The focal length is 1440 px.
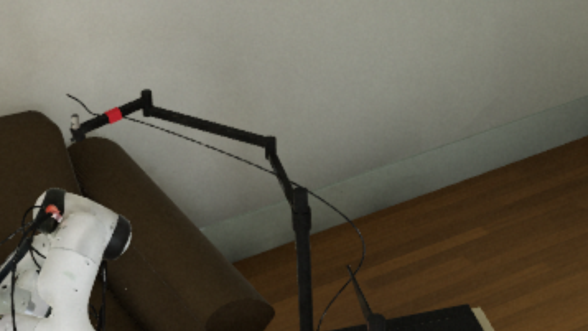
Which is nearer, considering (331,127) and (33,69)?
(33,69)

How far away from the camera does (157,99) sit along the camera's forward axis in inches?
177.86

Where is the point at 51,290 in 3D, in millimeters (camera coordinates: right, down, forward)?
(-488, 252, 2879)

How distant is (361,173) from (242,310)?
1.488 meters

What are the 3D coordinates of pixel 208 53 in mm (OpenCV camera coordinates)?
(-270, -353, 4538)

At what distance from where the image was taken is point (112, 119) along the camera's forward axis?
3.552 metres

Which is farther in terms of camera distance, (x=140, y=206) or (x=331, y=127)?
(x=331, y=127)

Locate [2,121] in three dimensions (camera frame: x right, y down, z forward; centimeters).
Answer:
(-83.7, -12.8, 410.8)

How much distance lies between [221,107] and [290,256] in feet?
2.129

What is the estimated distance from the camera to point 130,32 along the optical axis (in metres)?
4.351

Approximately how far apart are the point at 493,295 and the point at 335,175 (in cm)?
70.2

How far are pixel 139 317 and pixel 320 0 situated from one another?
49.63 inches

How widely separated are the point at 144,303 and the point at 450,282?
1.280 meters

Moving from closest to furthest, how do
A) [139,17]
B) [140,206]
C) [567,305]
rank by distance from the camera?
[140,206]
[139,17]
[567,305]

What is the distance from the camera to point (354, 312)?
4742 millimetres

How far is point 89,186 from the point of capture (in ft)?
13.821

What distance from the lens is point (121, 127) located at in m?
4.495

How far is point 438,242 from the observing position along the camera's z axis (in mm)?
5061

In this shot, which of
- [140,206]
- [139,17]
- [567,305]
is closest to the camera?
[140,206]

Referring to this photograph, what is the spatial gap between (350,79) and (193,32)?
2.195 feet

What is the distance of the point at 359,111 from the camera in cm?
498.7

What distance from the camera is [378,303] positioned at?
477.6 centimetres
